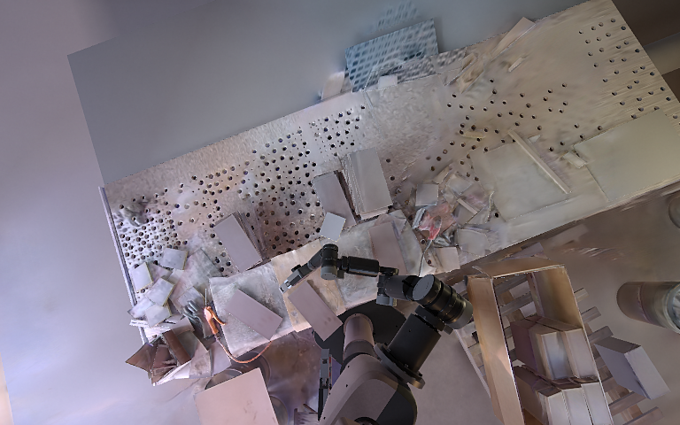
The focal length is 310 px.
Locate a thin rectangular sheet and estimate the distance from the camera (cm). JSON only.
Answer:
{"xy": [656, 159], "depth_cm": 157.8}

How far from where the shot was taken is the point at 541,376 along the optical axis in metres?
1.80

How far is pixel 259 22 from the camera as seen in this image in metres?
1.82

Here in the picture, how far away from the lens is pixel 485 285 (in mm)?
1763

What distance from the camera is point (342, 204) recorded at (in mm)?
1510

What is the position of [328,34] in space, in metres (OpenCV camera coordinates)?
(-0.065, -1.046, 1.791)

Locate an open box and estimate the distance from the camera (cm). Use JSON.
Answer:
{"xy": [552, 284], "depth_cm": 183.2}

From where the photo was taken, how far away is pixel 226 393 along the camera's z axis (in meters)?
1.82

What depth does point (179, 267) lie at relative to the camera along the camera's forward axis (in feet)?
5.21

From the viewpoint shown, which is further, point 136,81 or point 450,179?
point 136,81

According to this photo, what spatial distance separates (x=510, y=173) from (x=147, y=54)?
218.6cm

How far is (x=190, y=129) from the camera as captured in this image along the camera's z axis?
1.74 m

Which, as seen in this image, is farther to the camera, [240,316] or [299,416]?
[299,416]

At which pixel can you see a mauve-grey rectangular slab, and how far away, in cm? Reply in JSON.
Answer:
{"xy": [243, 310], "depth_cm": 150.0}

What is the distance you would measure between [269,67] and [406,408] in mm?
1768

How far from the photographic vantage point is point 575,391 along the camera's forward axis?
5.287ft

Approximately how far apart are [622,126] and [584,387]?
1394mm

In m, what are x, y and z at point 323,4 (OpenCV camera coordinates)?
(-0.098, -1.240, 1.823)

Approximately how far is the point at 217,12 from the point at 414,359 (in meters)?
2.12

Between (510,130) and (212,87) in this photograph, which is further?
(212,87)

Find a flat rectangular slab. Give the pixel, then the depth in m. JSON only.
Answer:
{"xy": [235, 233], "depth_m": 1.522}
